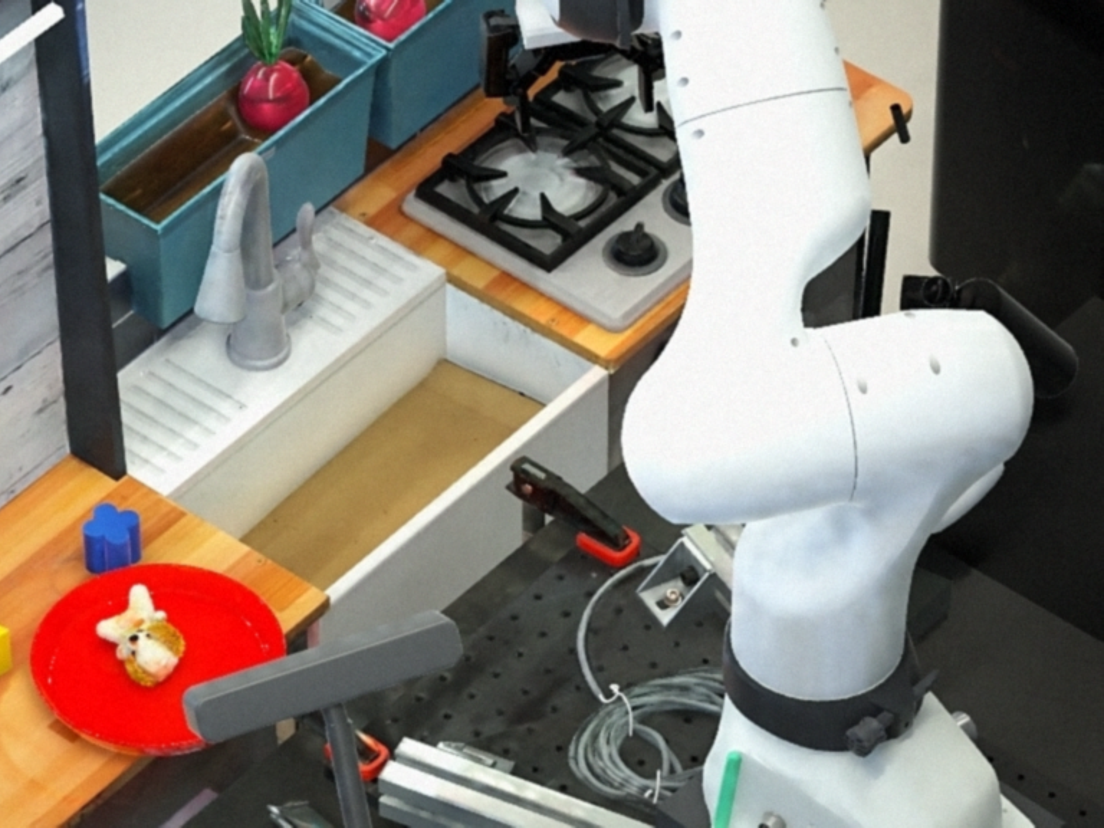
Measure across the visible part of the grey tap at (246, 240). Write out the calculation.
True size ≈ 12.5 cm
Edges: (227, 324), (264, 163)
Apparent size = √((264 − 227)² + (324 − 163)²) = 165 px
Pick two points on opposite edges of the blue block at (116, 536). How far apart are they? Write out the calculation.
True size ≈ 4.3 cm
Edges: (83, 539), (140, 535)
Apparent size = √((140 − 83)² + (539 − 535)²) = 57 px
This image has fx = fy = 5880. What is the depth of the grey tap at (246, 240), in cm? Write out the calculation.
Distance = focal length × true size / apparent size = 5880 × 12.5 / 165 = 445.5 cm
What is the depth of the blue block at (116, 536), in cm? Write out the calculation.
Distance = focal length × true size / apparent size = 5880 × 4.3 / 57 = 443.6 cm
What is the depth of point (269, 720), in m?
3.605
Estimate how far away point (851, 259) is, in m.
4.719
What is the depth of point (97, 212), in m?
4.188
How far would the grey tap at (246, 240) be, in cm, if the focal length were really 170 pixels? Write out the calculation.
Distance = focal length × true size / apparent size = 170 × 12.5 / 165 = 12.9 cm
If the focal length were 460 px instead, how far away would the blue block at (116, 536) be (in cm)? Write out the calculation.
Distance = focal length × true size / apparent size = 460 × 4.3 / 57 = 34.7 cm
